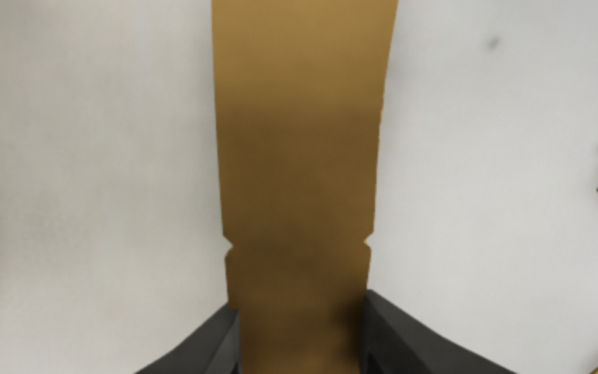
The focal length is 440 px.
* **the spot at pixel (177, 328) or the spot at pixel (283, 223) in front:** the spot at pixel (283, 223)
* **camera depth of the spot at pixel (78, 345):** 14 cm
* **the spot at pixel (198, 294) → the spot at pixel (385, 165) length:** 7 cm
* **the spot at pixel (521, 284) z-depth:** 13 cm
